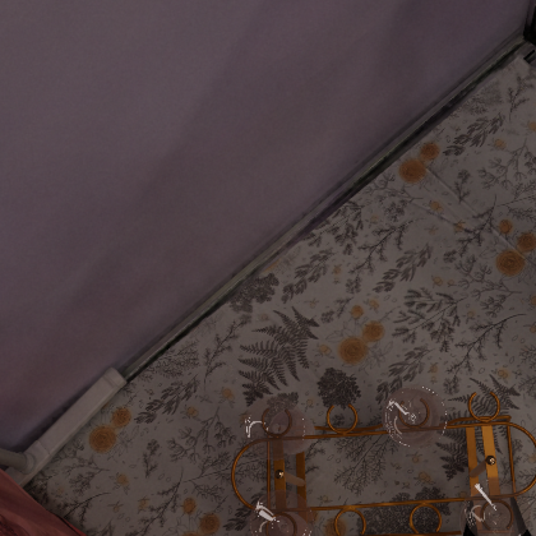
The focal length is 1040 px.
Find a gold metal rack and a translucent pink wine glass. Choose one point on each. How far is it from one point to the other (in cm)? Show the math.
Gold metal rack: at (493, 467), depth ~ 112.4 cm
Translucent pink wine glass: at (495, 509), depth ~ 110.7 cm
Difference across the image ~ 4.1 cm
Depth difference = 112.4 - 110.7 = 1.7 cm
Straight-line distance = sqrt(difference across the image**2 + depth difference**2) = sqrt(4.1**2 + 1.7**2) = 4.4 cm
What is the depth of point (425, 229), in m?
1.561
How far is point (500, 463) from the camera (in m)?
1.443
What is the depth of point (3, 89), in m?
0.867
